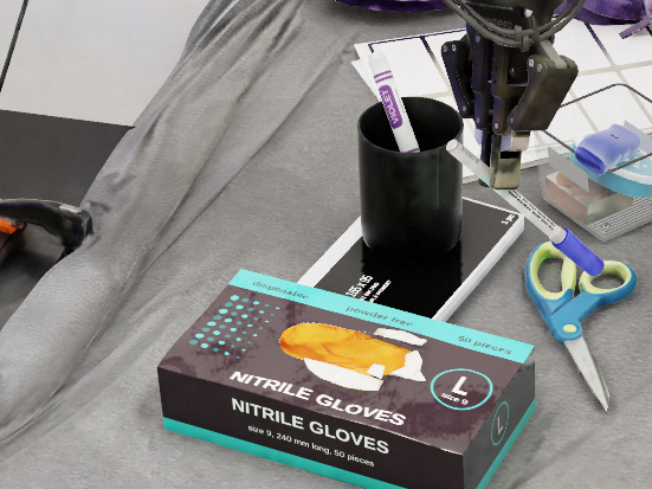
The z-distance from the camera to the glove box at column 304, row 360 is 5.5 ft.
The Euclidean distance from the glove box at column 304, row 360 to the spot at pixel column 76, row 122 measures 1.6 ft.
Between the marker at column 543, row 222 and the spot at pixel column 200, row 147, the object deeper in the scene is the spot at pixel column 200, row 147.
The distance from the camera to the spot at pixel column 591, row 15 is 7.1 ft.
In camera coordinates, the spot at pixel column 575, row 49 has a depth of 7.0 ft.
